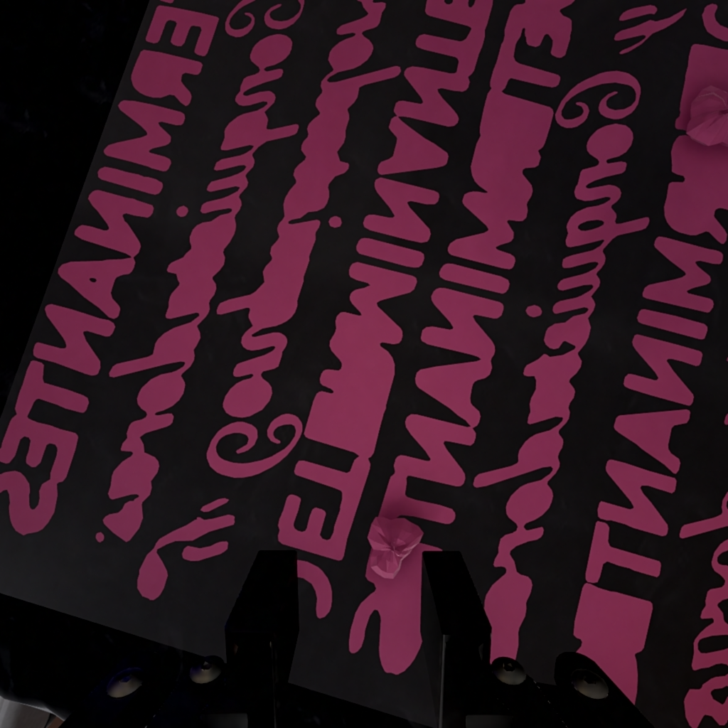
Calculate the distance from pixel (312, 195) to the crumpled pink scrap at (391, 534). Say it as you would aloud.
ten centimetres

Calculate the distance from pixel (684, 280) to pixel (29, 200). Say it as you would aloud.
twenty-one centimetres

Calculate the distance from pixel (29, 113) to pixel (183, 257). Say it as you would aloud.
seven centimetres

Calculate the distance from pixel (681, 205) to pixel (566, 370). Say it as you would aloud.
six centimetres

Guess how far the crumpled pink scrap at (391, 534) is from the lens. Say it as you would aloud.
twelve centimetres

